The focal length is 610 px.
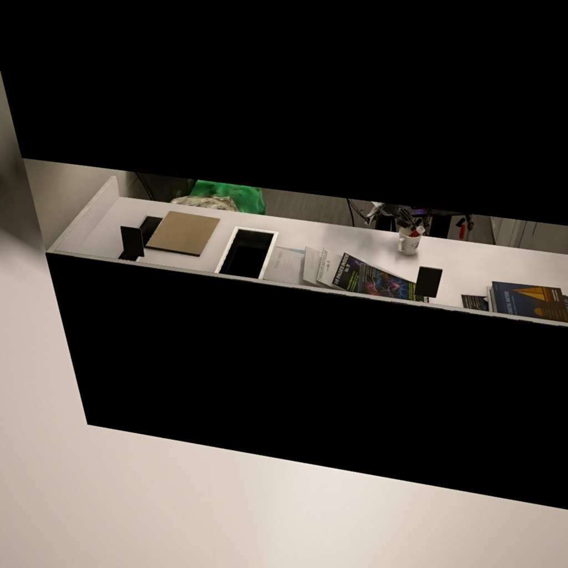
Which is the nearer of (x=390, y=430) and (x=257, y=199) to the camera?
(x=390, y=430)

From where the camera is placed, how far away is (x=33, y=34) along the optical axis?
1.728 m

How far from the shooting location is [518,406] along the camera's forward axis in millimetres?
2254

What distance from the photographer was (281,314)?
2192mm

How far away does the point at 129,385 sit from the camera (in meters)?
2.584

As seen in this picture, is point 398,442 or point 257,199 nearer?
point 398,442

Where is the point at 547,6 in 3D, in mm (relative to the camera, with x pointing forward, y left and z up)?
(1455, -624, 658)

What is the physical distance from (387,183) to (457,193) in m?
0.205

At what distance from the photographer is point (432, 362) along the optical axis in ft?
7.214

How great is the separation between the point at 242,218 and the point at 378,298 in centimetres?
81.9

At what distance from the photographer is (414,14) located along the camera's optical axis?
59.73 inches

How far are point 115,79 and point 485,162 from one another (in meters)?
1.076

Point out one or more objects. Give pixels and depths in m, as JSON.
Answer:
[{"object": "white mug", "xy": [402, 242], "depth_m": 2.443}, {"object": "brown sheet", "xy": [170, 237], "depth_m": 2.502}, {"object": "grey magazine", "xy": [309, 268], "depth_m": 2.205}]

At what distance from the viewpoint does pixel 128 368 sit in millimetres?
2518

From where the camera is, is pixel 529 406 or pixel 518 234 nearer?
pixel 529 406

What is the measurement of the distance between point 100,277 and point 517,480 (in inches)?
72.26

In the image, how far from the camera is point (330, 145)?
1.766 meters

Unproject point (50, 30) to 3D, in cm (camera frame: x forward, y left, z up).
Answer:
(171.1, 65.2, 70.7)
